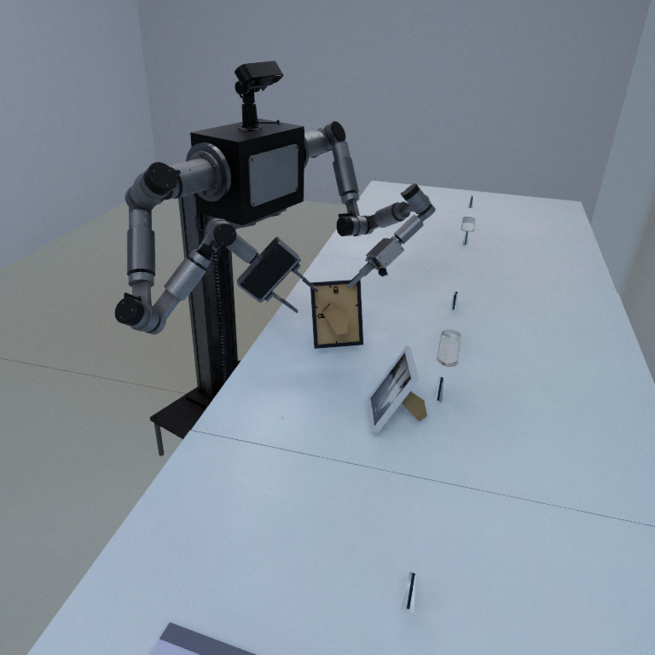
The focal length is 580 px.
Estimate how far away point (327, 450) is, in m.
1.42
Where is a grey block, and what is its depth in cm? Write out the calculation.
Location: (409, 585)
Endpoints: (407, 608), (413, 573)
Size in the image = √((413 − 407)² + (608 − 573)²) = 36 px
True size ≈ 6.7 cm
Depth = focal length × true size / size in the image = 580 × 6.7 / 36 = 107.9 cm
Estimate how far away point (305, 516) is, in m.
1.24
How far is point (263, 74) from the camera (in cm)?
153.2
